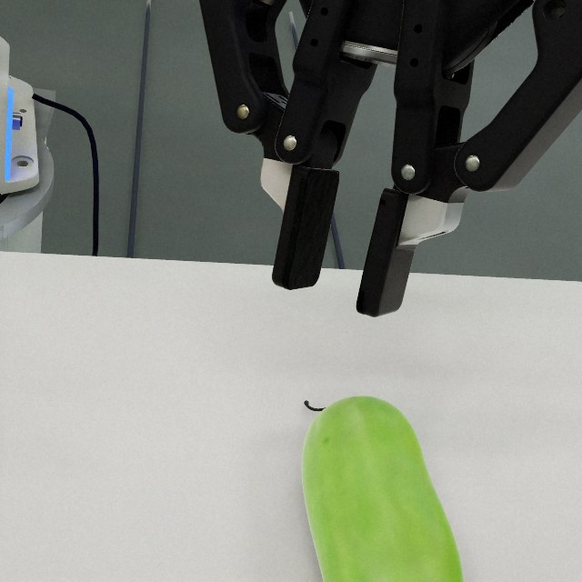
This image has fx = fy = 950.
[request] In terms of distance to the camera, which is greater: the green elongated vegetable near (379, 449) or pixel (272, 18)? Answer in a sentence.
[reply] The farther one is the green elongated vegetable near (379, 449).
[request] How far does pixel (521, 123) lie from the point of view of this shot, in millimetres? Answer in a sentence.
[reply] It's about 253mm away.
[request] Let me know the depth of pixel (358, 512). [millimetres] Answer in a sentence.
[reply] I'd estimate 345mm.
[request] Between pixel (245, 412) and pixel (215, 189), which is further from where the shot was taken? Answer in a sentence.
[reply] That would be pixel (215, 189).
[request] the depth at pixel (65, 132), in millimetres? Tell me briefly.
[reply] 2003mm, roughly.
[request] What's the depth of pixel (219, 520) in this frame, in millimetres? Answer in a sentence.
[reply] The camera is 386mm from pixel (219, 520).
